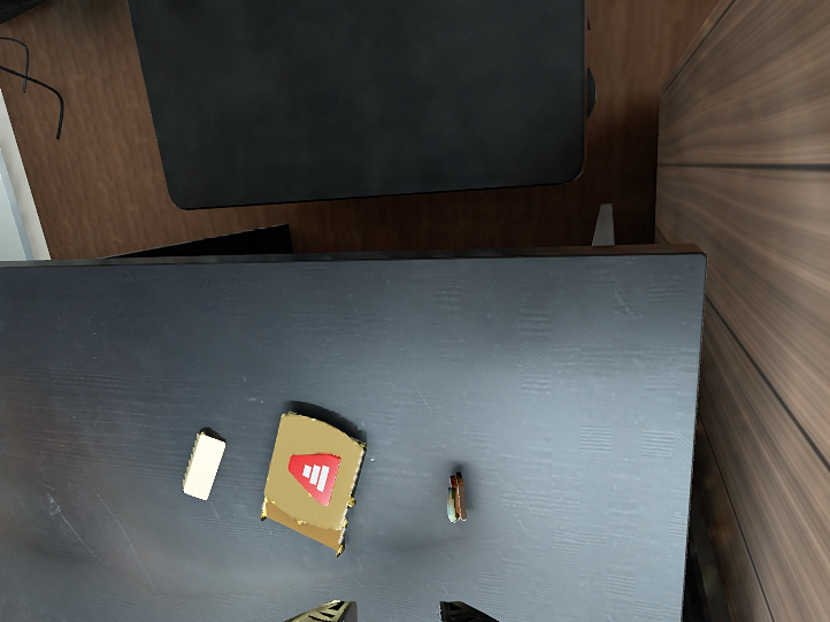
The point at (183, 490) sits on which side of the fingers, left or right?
left
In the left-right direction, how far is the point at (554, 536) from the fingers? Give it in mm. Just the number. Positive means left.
-50
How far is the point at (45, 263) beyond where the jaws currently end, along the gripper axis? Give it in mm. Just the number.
102
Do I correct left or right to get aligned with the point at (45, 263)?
left
